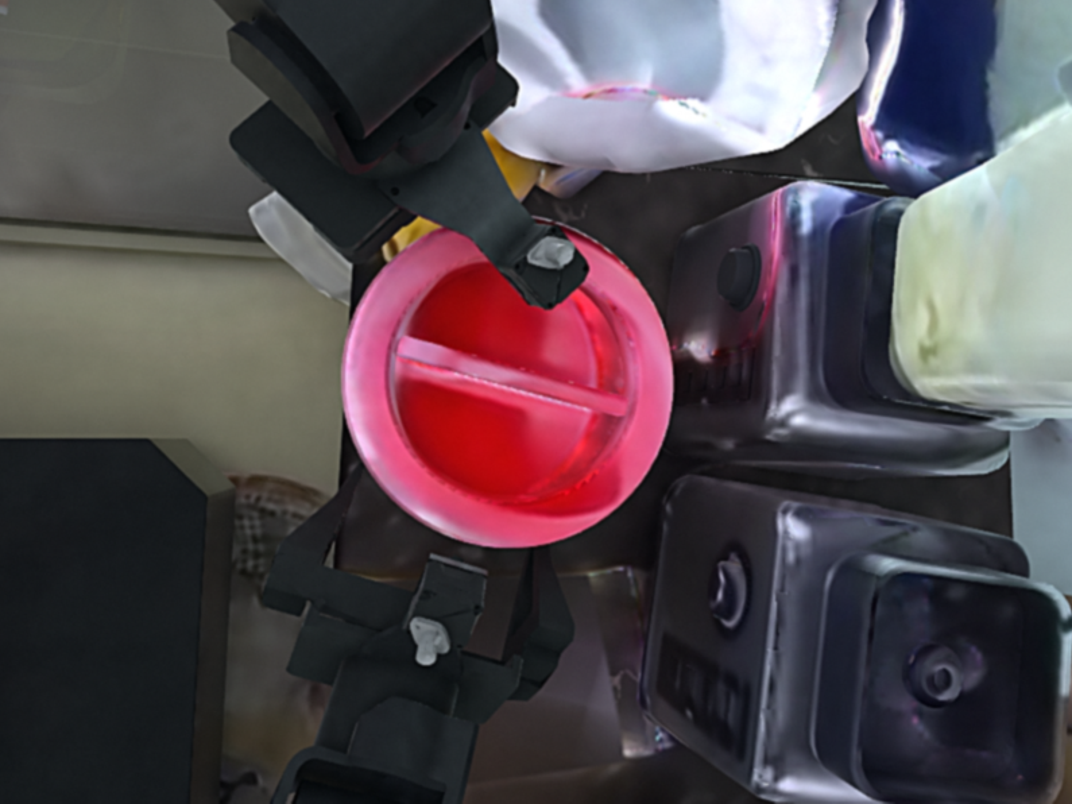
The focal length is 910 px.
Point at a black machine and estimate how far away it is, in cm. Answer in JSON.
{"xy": [877, 668], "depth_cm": 50.8}
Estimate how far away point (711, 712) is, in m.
0.56
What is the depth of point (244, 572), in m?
1.19
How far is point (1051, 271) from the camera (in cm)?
36.6
